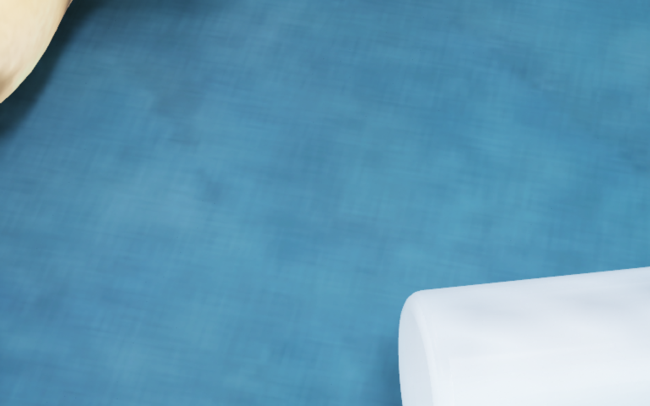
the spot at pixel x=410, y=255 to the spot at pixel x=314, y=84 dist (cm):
7.4
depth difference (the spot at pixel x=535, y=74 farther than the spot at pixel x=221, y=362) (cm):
8.4
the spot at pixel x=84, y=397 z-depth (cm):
46.0
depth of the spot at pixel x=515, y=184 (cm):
51.9
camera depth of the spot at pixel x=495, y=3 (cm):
57.8
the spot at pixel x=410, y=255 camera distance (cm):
49.9
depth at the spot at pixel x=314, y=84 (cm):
54.8
